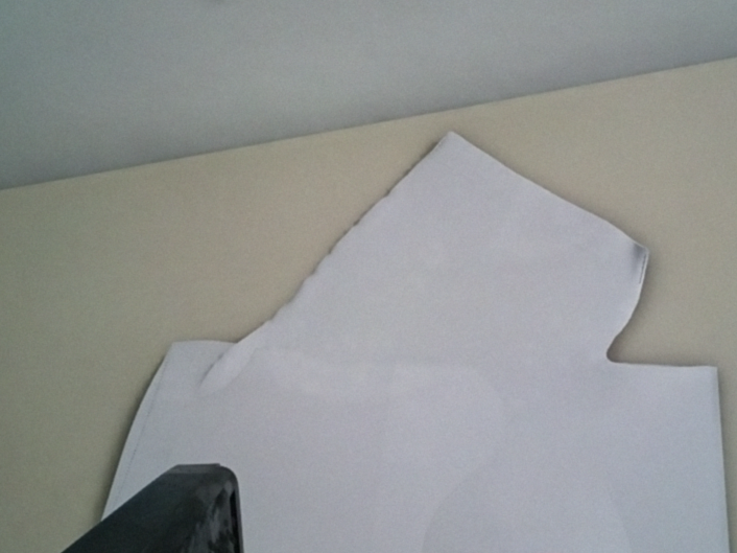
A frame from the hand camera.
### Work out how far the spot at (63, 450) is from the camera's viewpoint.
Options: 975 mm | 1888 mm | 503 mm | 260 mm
503 mm

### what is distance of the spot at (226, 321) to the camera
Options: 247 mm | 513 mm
513 mm

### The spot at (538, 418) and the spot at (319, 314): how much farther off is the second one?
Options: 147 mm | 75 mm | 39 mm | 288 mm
75 mm

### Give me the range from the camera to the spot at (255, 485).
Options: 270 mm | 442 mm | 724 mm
442 mm

